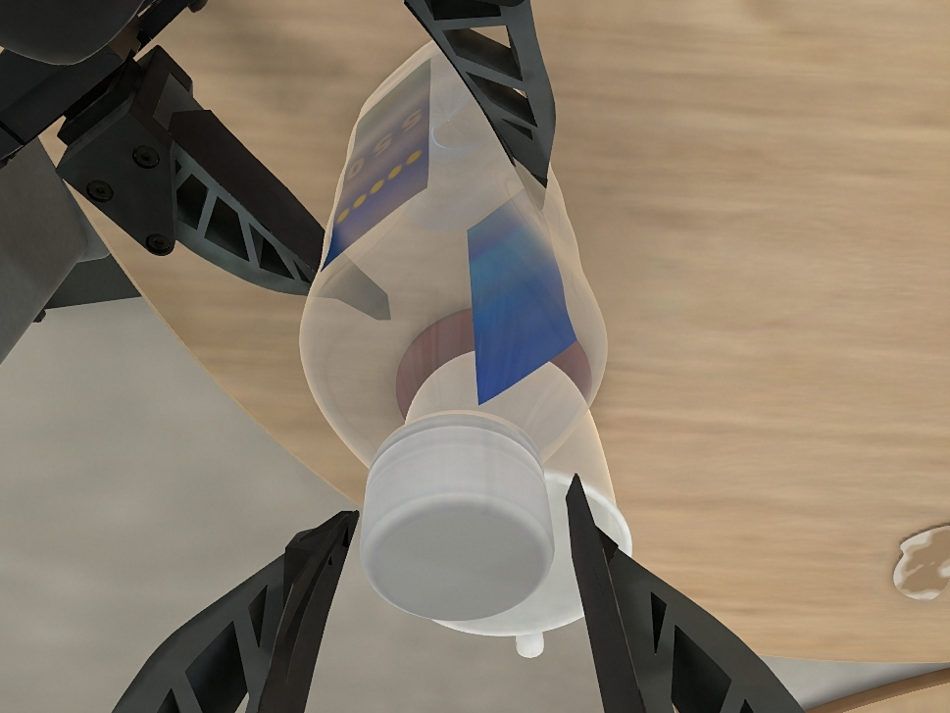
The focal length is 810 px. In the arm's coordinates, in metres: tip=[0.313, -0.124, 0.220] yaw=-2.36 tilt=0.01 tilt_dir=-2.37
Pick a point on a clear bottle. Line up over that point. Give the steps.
Clear bottle: pixel (457, 234)
Going straight down, the gripper lands at: (449, 145)
Gap right in the image ~ 0.001 m
Gap up in the image ~ 0.032 m (measured in the arm's xy plane; from this camera angle, the point appears below the landing spot)
Image right, in the arm's axes = (cos(yaw), sin(yaw)) = (cos(-2.36), sin(-2.36)) = (-0.710, -0.704)
Image up, in the arm's axes = (-sin(yaw), cos(yaw)) = (0.704, -0.710)
Move = gap right * image right + gap up * image up = 0.001 * (-0.710, -0.704) + 0.032 * (0.704, -0.710) = (0.022, -0.023) m
Target = tip + move = (0.313, -0.124) + (0.022, -0.023) = (0.335, -0.147) m
Length of the move = sqrt(0.022**2 + (-0.023)**2) = 0.032 m
Lined up before moving (within 0.02 m)? 0.032 >= 0.02, so no
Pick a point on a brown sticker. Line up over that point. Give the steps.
Brown sticker: pixel (914, 580)
Going straight down, the gripper lands at: (449, 145)
Gap right in the image ~ 0.272 m
Gap up in the image ~ -0.275 m
Image right, in the arm's axes = (cos(yaw), sin(yaw)) = (cos(-2.36), sin(-2.36)) = (-0.710, -0.704)
Image up, in the arm's axes = (-sin(yaw), cos(yaw)) = (0.704, -0.710)
Move = gap right * image right + gap up * image up = 0.272 * (-0.710, -0.704) + (-0.275) * (0.704, -0.710) = (-0.387, 0.004) m
Target = tip + move = (0.313, -0.124) + (-0.387, 0.004) = (-0.074, -0.120) m
Length of the move = sqrt((-0.387)**2 + 0.004**2) = 0.387 m
Lined up before moving (within 0.02 m)? 0.387 >= 0.02, so no
